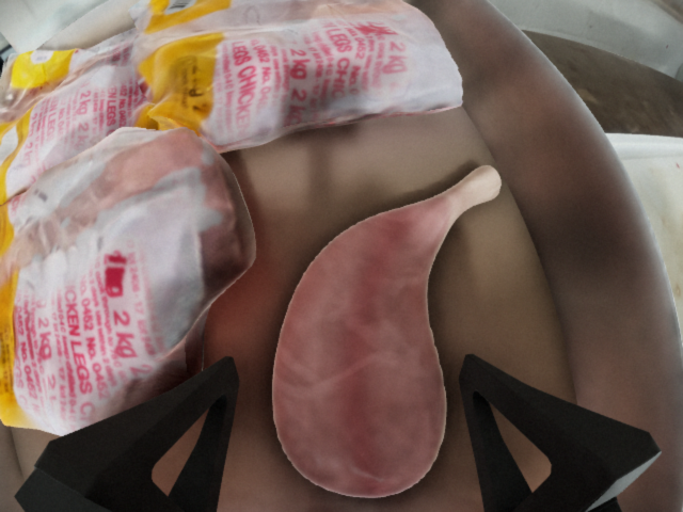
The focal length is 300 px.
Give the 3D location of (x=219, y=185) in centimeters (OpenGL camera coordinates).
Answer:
(-5.2, 3.0, -12.1)

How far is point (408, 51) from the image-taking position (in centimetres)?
14.0

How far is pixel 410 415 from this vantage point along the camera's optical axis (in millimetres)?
102

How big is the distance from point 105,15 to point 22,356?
29.0 cm

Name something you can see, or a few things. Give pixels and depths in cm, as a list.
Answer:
- pink chicken leg [343,387]: 10.5 cm

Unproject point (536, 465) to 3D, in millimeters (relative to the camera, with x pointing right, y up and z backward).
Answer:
(103, -111, -110)

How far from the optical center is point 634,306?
8.1 cm

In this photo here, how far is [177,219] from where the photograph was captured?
0.354 ft

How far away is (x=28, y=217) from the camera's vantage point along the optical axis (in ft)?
0.37

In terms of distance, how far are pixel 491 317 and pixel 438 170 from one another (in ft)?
0.28

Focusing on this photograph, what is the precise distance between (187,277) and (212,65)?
0.12 m

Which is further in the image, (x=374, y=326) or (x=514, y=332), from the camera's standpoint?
(x=514, y=332)

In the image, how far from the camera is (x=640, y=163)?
0.16 m

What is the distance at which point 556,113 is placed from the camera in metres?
0.10

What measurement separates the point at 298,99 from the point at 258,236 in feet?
0.25

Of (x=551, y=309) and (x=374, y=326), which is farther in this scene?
(x=551, y=309)

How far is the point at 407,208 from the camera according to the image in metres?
0.14

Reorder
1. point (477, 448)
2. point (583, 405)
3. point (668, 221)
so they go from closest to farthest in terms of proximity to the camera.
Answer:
point (477, 448) < point (583, 405) < point (668, 221)
